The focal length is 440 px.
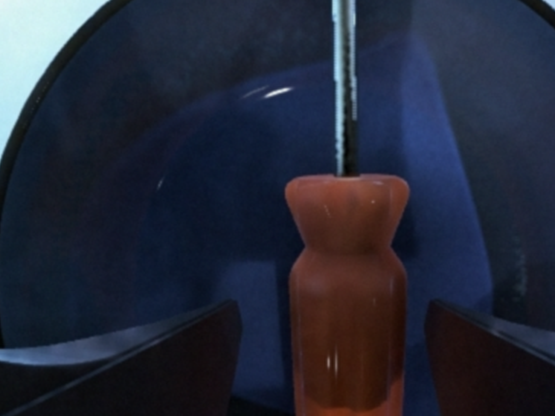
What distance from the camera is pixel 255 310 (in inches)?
5.81

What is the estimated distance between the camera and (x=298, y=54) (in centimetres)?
13.6

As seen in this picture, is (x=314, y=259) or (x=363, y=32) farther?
(x=363, y=32)

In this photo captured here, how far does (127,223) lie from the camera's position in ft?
0.460

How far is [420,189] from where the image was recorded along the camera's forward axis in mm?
142

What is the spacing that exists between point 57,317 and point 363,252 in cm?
9.2

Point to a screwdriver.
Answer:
(352, 337)

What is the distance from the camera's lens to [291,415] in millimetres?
140

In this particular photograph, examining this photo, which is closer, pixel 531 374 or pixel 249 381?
pixel 531 374

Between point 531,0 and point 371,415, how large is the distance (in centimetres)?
11.3

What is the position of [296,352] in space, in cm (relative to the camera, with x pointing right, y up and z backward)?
(0.4, -3.8, -11.1)

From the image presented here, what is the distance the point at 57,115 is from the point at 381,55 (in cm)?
10.0

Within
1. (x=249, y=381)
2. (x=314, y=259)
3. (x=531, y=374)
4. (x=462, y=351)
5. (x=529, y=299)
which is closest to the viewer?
(x=531, y=374)

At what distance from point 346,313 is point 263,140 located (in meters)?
0.072

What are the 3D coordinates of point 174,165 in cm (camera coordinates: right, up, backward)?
(-3.5, 1.4, -14.5)

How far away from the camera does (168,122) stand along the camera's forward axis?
5.44 inches

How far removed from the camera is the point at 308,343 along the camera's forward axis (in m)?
0.102

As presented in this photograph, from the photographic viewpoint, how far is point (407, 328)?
0.457ft
